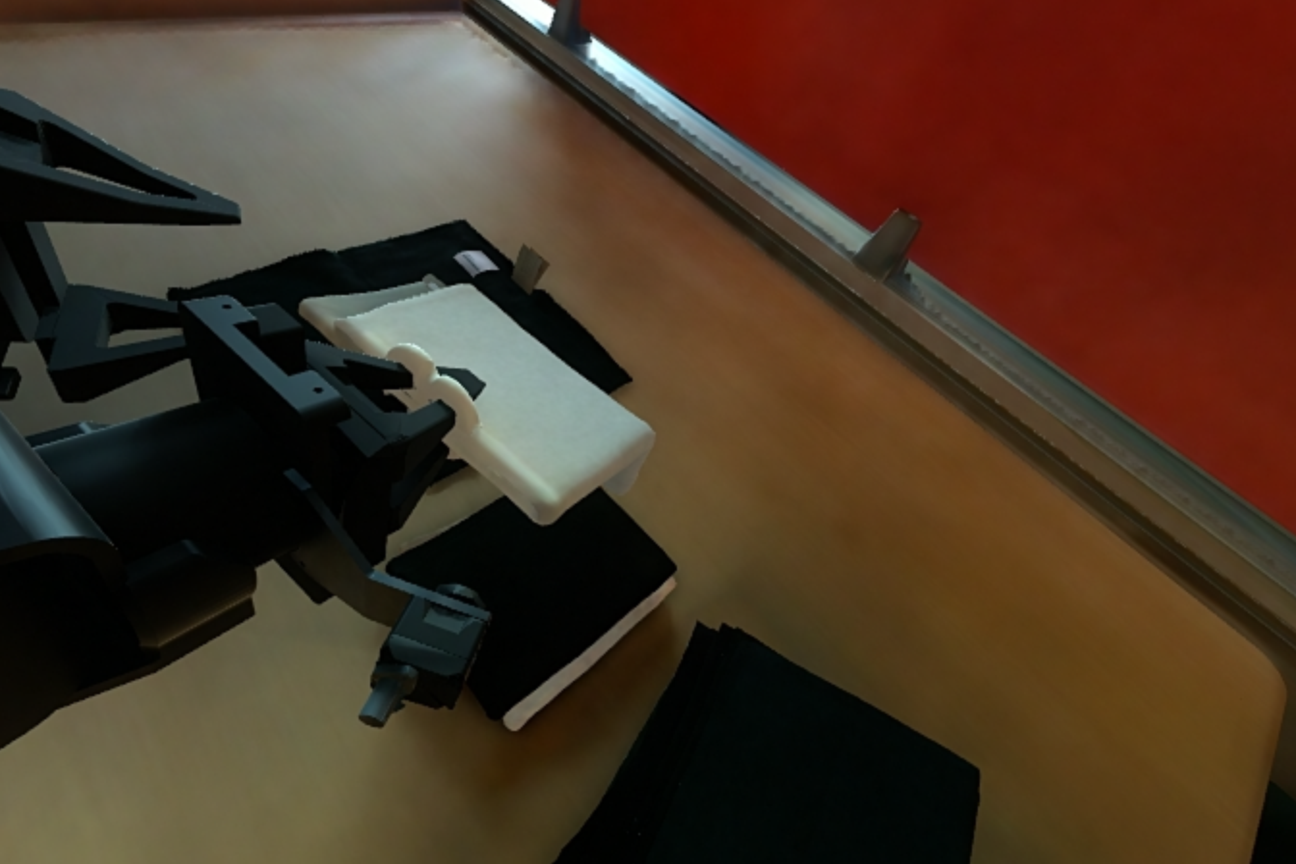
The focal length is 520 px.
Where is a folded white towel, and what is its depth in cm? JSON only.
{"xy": [531, 434], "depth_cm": 23.4}
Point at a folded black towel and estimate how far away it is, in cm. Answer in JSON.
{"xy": [768, 826], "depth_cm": 26.5}
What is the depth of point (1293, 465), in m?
0.480
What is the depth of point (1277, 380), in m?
0.464
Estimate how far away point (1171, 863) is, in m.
0.381
